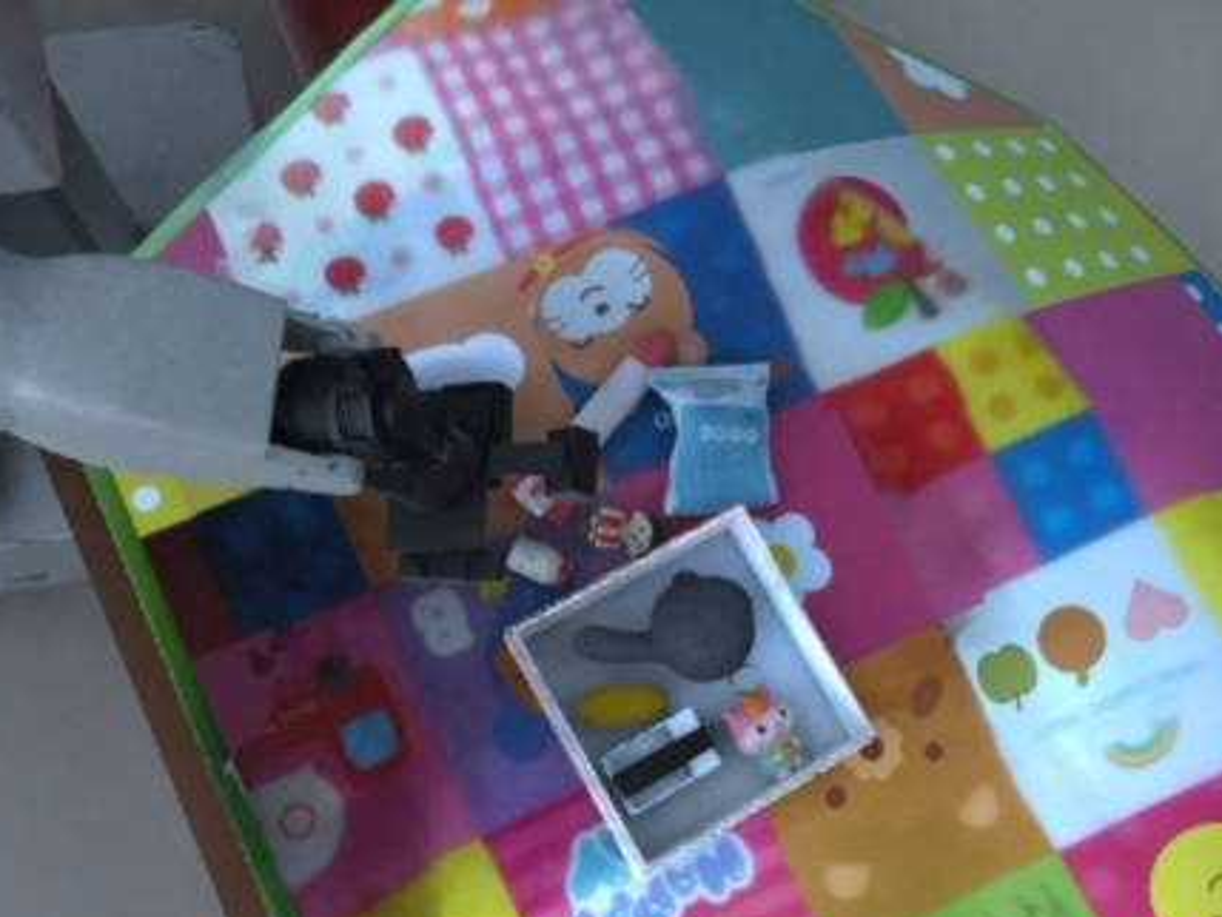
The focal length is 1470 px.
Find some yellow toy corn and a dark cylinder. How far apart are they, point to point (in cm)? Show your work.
Yellow toy corn: at (639, 699), depth ≈ 107.3 cm
Dark cylinder: at (642, 770), depth ≈ 105.1 cm
Gap in the image plane ≈ 4.8 cm
Depth gap = 107.3 - 105.1 = 2.2 cm
Distance = √(gap in the image plane² + depth gap²) = √(4.8² + 2.2²) = 5.3 cm
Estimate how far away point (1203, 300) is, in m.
1.364
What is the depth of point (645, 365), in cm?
113.4
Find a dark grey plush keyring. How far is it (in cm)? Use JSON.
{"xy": [685, 630], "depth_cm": 105.0}
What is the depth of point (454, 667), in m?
1.090
